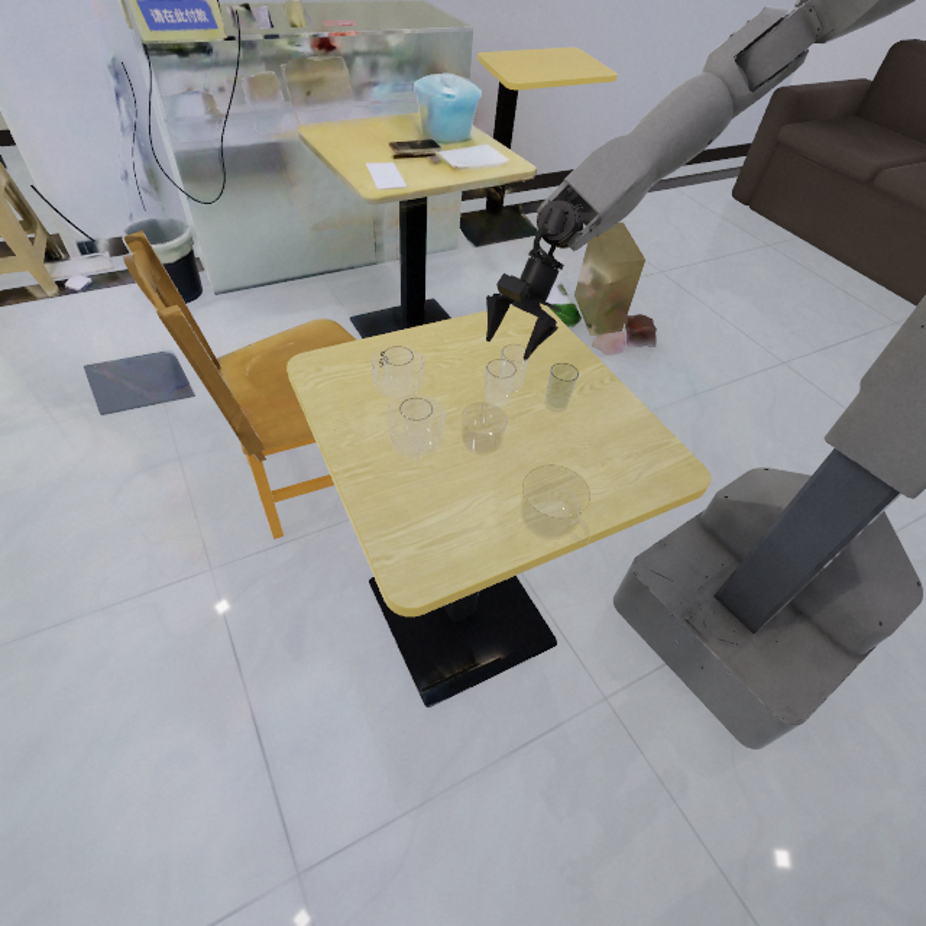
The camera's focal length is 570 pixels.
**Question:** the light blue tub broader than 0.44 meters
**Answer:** no

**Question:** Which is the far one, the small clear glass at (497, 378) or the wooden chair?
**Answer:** the wooden chair

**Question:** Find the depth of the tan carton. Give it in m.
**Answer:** 2.33 meters

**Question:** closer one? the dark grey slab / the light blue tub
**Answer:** the light blue tub

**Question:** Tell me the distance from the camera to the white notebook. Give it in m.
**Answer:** 1.84 meters

